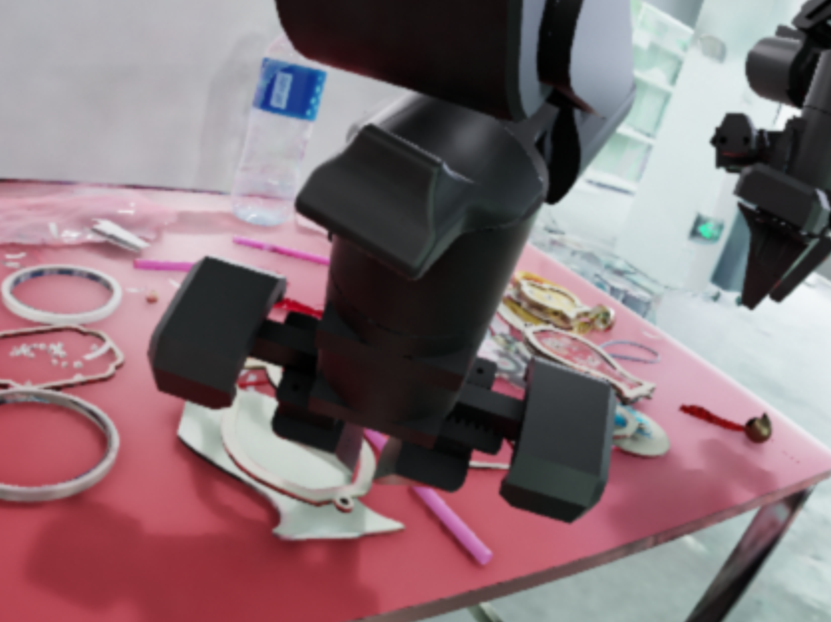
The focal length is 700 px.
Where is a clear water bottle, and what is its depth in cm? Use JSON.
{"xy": [269, 150], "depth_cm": 66.3}
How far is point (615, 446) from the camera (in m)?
0.48
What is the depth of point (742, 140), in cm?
45.6
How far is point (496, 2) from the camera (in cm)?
11.4
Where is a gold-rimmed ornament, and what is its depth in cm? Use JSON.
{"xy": [549, 295], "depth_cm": 71.6}
